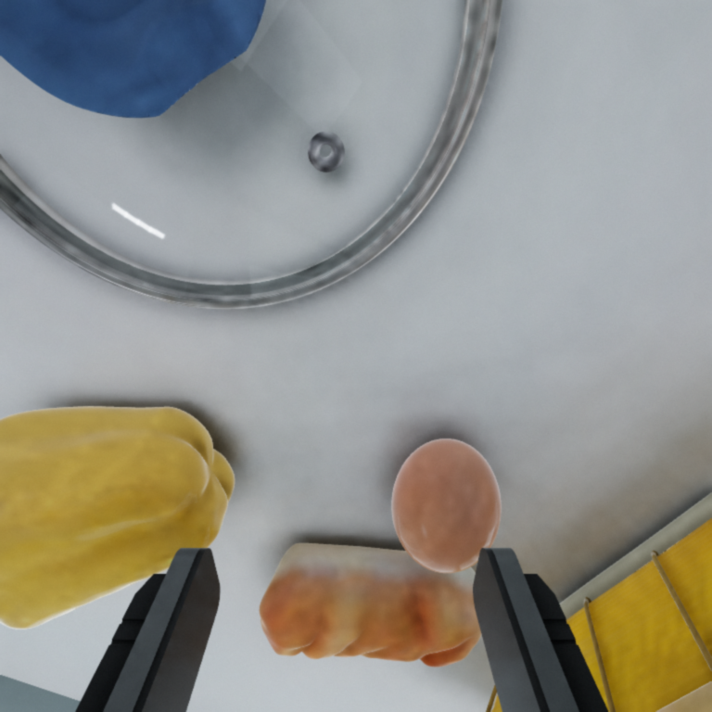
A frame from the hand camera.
Which one's closer to the fingers, the brown egg or the spot at pixel (x=133, y=89)? Answer in JSON. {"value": "brown egg"}
Which one's closer to the fingers, the spot at pixel (x=190, y=530) or the spot at pixel (x=449, y=164)? Answer in JSON. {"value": "spot at pixel (x=190, y=530)"}
